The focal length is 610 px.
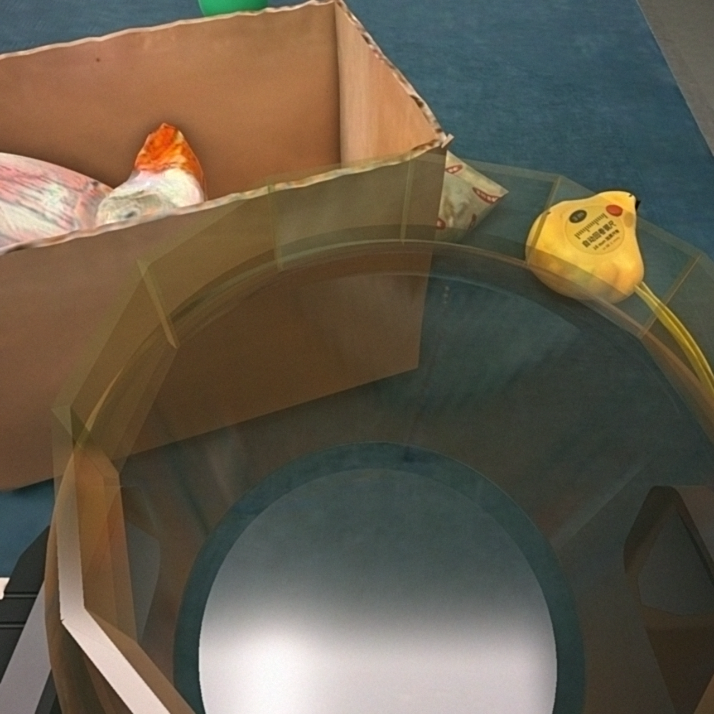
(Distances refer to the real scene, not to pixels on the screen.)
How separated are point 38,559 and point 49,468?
25.4 cm

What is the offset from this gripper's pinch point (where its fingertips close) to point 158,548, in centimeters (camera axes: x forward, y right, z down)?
(0.2, -3.9, 0.8)

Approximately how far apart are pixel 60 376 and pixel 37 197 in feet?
0.254

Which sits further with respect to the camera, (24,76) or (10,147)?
(10,147)

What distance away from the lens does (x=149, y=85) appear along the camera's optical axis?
0.994 ft

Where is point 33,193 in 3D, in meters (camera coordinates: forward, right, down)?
(0.261, -0.138, -0.070)

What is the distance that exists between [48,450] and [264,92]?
0.214 metres

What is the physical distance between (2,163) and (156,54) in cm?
9.1

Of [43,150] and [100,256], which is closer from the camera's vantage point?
[100,256]

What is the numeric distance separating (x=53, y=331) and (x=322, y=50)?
0.650ft

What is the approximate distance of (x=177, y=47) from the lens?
29.5 centimetres

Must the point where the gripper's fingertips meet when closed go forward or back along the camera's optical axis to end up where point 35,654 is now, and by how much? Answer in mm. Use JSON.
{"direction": "back", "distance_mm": 30}

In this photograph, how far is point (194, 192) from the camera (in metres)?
0.293

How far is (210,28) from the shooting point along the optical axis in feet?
0.967

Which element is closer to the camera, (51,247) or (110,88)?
(51,247)

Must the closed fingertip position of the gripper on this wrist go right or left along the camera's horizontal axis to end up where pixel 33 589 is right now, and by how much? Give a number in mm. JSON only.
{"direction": "left", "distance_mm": 49}

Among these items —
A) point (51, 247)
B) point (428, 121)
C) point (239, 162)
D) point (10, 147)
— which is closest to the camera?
point (51, 247)

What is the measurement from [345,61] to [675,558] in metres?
0.295

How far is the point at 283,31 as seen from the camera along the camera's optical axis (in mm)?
306

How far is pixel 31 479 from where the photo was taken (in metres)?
0.314

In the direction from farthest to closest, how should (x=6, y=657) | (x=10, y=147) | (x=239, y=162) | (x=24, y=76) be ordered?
(x=239, y=162) → (x=10, y=147) → (x=24, y=76) → (x=6, y=657)

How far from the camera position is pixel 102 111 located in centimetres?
30.3

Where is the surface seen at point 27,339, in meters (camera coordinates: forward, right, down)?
(0.232, -0.125, -0.007)

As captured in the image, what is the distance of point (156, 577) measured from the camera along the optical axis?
0.332 ft

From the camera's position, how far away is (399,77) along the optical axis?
0.257 m

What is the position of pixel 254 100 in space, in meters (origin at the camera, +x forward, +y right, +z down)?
(0.327, -0.055, -0.137)

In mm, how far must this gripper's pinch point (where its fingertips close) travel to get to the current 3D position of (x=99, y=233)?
153
